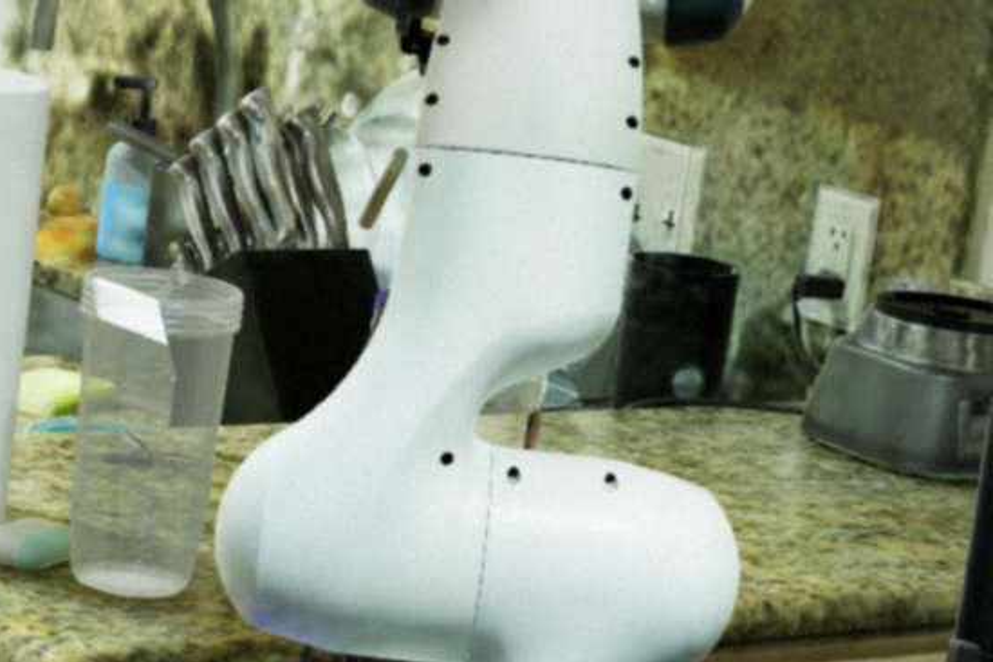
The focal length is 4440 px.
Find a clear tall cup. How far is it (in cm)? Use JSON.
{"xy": [143, 329], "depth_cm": 265.4}
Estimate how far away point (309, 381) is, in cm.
334.1
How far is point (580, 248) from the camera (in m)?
2.121
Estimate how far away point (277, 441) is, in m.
2.156
